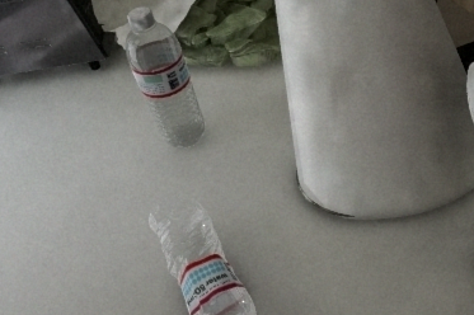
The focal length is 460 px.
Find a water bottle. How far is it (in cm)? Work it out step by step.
Position in the image: (184, 227)
Edge pixels: (183, 291), (231, 267)
Apparent size = √((231 - 183)² + (291 - 267)²) = 54 px
Physical size ≈ 5.1 cm
Distance = focal length × physical size / apparent size = 460 × 5.1 / 54 = 43.4 cm
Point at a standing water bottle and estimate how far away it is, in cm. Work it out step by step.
Position in the image: (148, 65)
Edge pixels: (142, 93), (190, 77)
Apparent size = √((190 - 142)² + (93 - 77)²) = 51 px
Physical size ≈ 6.1 cm
Distance = focal length × physical size / apparent size = 460 × 6.1 / 51 = 55.0 cm
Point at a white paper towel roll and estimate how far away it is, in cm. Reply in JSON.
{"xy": [380, 81], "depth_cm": 37.9}
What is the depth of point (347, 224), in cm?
51.9
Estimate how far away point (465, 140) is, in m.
0.48
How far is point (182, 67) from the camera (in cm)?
55.2
